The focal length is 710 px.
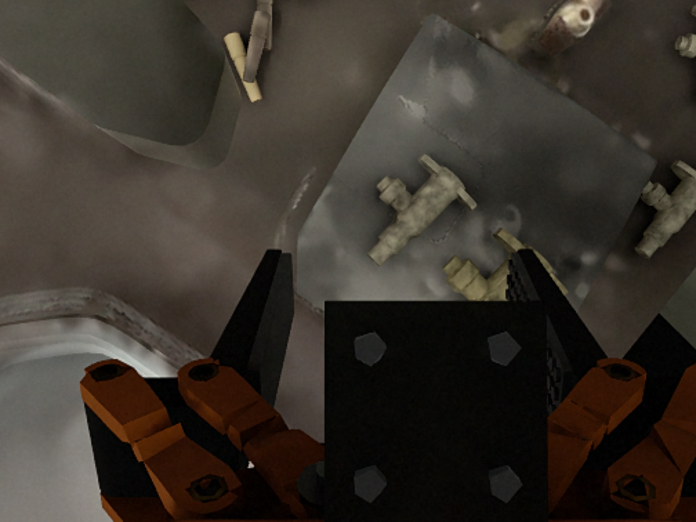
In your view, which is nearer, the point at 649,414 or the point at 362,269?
the point at 649,414

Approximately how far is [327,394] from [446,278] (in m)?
0.22

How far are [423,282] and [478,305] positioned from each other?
0.22 meters

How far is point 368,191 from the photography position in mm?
305

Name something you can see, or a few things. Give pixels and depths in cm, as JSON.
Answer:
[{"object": "grey machine", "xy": [159, 86], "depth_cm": 27.4}]

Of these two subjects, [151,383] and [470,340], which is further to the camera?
[151,383]

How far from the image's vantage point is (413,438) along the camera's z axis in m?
0.09

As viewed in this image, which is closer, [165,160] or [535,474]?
[535,474]

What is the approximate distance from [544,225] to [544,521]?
239 mm

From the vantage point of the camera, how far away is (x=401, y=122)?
0.31 metres

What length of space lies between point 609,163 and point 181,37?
19.2 cm

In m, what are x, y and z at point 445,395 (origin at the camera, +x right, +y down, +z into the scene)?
(0.012, 0.016, 0.086)

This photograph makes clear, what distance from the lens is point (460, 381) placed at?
0.09m

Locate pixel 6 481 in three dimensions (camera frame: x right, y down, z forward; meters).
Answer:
(-0.138, 0.089, 0.296)

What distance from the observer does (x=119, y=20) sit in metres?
0.27

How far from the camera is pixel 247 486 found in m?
0.12

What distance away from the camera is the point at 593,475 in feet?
0.39

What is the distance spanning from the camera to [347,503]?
0.09 metres
